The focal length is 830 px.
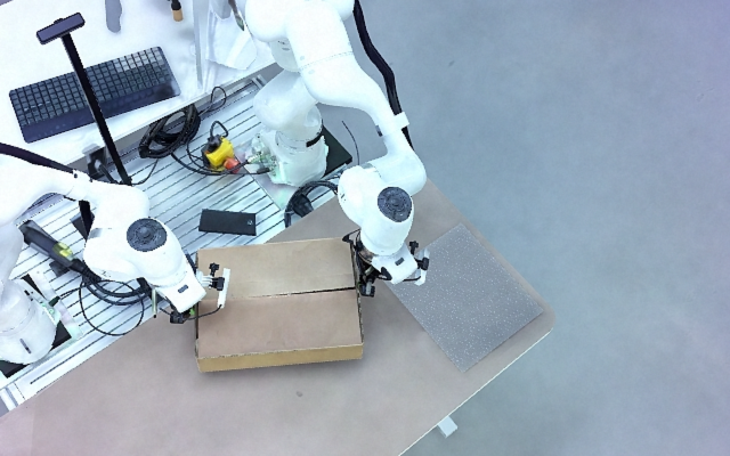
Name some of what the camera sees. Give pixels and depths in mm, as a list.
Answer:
- keyboard (123, 75): 2296 mm
- stop switch (225, 159): 2234 mm

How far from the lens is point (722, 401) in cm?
283.5

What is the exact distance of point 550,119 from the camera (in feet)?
11.143

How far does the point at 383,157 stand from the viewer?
1648 millimetres

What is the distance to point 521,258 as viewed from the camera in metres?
3.066

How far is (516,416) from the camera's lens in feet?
9.073

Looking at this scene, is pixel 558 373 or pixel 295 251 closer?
pixel 295 251

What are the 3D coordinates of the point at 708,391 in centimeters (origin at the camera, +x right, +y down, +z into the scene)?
(118.2, 56.2, 285.0)

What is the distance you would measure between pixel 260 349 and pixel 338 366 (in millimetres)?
222

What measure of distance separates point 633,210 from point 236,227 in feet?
5.607

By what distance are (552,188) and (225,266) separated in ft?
5.772

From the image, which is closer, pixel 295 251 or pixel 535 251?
pixel 295 251

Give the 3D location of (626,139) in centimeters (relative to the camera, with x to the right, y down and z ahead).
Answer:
(106.3, -35.9, 336.7)

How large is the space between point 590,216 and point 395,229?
1.812 m

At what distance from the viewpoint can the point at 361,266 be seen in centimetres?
171.1

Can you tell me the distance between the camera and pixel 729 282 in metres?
3.068

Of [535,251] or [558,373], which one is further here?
[535,251]

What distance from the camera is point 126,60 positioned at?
2329mm
